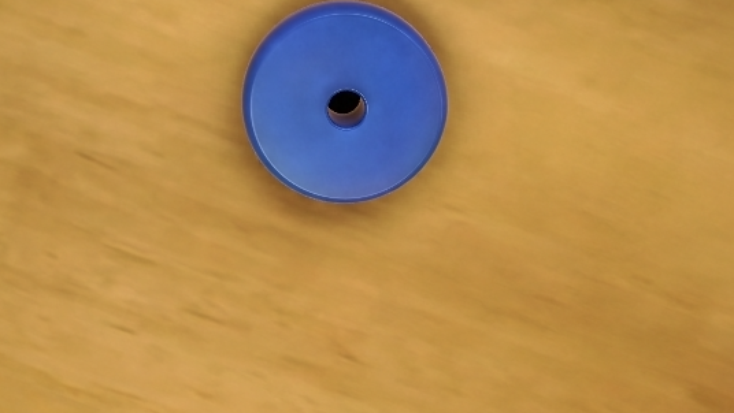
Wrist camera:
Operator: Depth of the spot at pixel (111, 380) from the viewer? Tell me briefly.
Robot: Somewhere near 235 millimeters.
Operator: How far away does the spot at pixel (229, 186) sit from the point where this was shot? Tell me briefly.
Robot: Roughly 223 millimeters.
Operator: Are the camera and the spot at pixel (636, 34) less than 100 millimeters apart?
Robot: No.
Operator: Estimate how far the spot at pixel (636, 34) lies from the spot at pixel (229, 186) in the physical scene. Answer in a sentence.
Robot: They're about 84 millimeters apart.
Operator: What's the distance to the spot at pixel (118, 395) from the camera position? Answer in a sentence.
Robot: The spot at pixel (118, 395) sits about 236 millimeters away.
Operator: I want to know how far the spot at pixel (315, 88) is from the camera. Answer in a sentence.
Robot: It's 207 millimeters away.
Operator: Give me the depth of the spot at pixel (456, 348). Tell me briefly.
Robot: About 236 millimeters.
